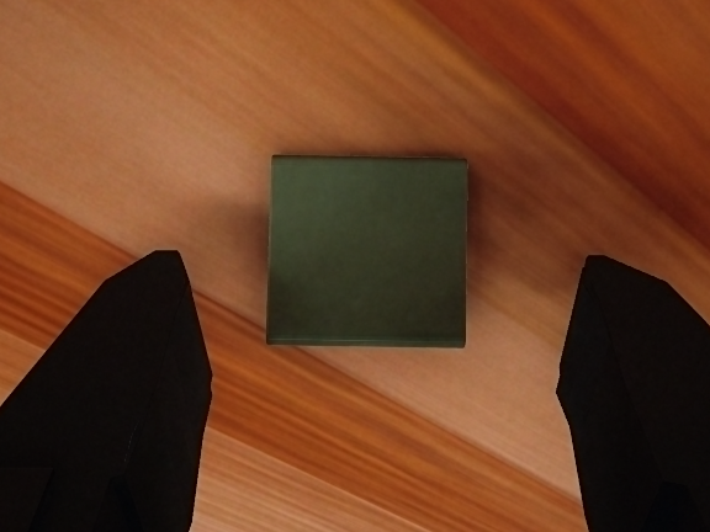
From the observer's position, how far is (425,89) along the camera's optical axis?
104mm

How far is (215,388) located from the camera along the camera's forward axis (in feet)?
0.475

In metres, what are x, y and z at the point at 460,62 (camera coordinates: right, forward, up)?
(0.014, 0.101, 0.028)

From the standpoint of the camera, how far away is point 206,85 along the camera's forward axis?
0.104 meters

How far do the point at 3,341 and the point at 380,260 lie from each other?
0.250 feet

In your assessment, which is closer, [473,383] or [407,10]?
[407,10]

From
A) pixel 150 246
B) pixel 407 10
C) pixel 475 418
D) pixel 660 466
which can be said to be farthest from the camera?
pixel 475 418

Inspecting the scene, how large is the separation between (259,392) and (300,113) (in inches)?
2.42

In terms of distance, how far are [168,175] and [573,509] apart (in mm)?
119

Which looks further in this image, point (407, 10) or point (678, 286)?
point (678, 286)

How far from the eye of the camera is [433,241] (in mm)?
108

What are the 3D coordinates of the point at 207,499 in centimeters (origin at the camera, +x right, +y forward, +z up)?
(-3.4, 16.9, -5.3)

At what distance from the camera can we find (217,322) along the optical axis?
133mm

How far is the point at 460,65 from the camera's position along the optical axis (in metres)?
0.101

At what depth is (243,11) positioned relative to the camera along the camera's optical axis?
9.7 centimetres

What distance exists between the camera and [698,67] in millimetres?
101
